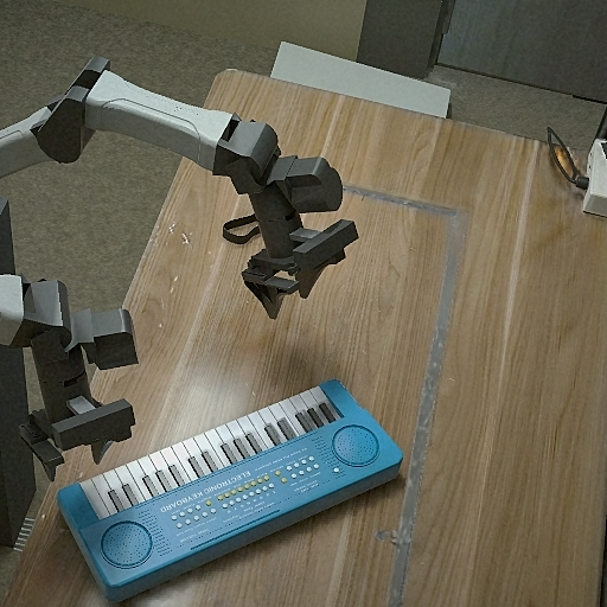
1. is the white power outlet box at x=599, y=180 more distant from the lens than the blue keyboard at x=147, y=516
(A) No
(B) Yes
B
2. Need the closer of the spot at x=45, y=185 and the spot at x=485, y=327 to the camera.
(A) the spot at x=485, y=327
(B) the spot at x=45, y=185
A
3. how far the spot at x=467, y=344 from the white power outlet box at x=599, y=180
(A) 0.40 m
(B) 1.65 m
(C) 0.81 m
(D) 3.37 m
A
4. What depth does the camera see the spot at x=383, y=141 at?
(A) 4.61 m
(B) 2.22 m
B
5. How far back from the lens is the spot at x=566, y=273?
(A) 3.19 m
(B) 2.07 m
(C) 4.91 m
B
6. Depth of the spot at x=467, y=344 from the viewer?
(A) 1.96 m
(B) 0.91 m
A
